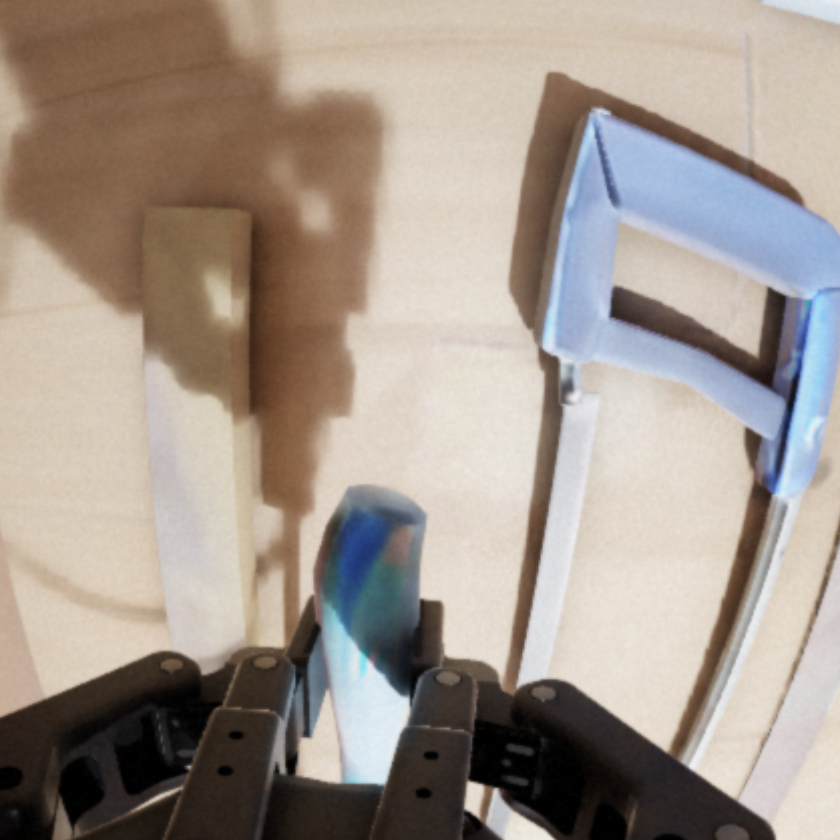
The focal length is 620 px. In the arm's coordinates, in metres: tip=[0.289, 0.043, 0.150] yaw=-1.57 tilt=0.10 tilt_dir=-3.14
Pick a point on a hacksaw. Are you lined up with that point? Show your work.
Hacksaw: at (672, 183)
Where the gripper would land: (394, 527)
Gap right in the picture ~ 0.084 m
Gap up in the picture ~ 0.128 m
Picture right, in the arm's axes = (cos(yaw), sin(yaw)) = (cos(-1.57), sin(-1.57)) = (0.001, -1.000)
Picture up, in the arm's axes = (-sin(yaw), cos(yaw)) = (1.000, 0.001)
Move = gap right * picture right + gap up * picture up = 0.084 * (0.001, -1.000) + 0.128 * (1.000, 0.001) = (0.128, -0.084) m
Goal = tip + move = (0.289, 0.043) + (0.128, -0.084) = (0.417, -0.041) m
Distance to move = sqrt(0.128**2 + (-0.084)**2) = 0.153 m
Lined up (within 0.02 m)? 0.153 >= 0.02, so no
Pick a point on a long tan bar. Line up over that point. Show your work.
Long tan bar: at (185, 304)
Where the gripper would land: (394, 527)
Gap right in the picture ~ -0.070 m
Gap up in the picture ~ 0.082 m
Picture right, in the arm's axes = (cos(yaw), sin(yaw)) = (cos(-1.57), sin(-1.57)) = (0.001, -1.000)
Picture up, in the arm's axes = (-sin(yaw), cos(yaw)) = (1.000, 0.001)
Move = gap right * picture right + gap up * picture up = -0.070 * (0.001, -1.000) + 0.082 * (1.000, 0.001) = (0.082, 0.070) m
Goal = tip + move = (0.289, 0.043) + (0.082, 0.070) = (0.371, 0.113) m
Distance to move = sqrt(0.082**2 + 0.070**2) = 0.108 m
Lined up to begin with (within 0.02 m)? 0.108 >= 0.02, so no
